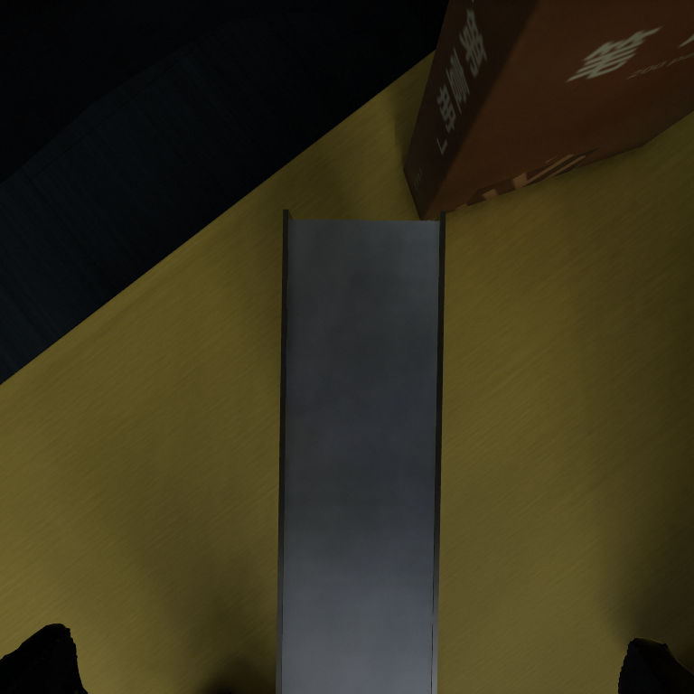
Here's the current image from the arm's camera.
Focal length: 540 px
1. In the wrist cam, what up/down offset separates the end effector's pointing axis from the spot at <679, 109> (cm)? Format: JSON Count down as positive.
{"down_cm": -8.1}
2. In the wrist cam, what up/down offset separates the end effector's pointing axis from the spot at <198, 661> (cm)? Format: JSON Use signs: + is down.
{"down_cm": 28.5}
3. left or right of the jaws: the spot at <482, 434>
Format: JSON
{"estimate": "right"}
